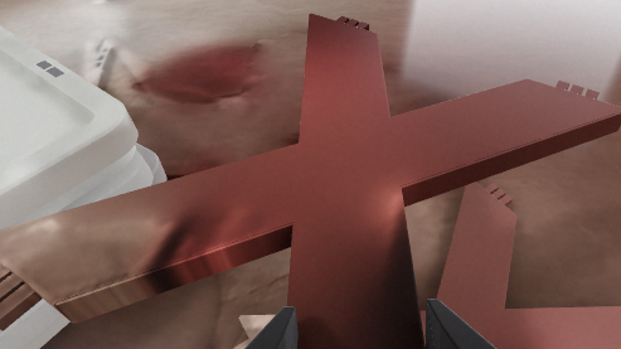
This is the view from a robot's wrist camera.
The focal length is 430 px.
The point at (460, 328) — depth?
The distance from the camera to the point at (460, 328) is 8.4 cm.
Estimate depth: the point at (44, 116).
Seen from the camera, the point at (44, 116) lies at a depth of 23.1 cm.
From where the camera is, is the point at (415, 194) the more distant one compared to the point at (88, 140)?
no
Give me the range from the camera to the point at (421, 168).
From the lens, the point at (421, 168) is about 14.5 cm away.
the camera and the point at (333, 316) less than 5.3 cm apart?
no
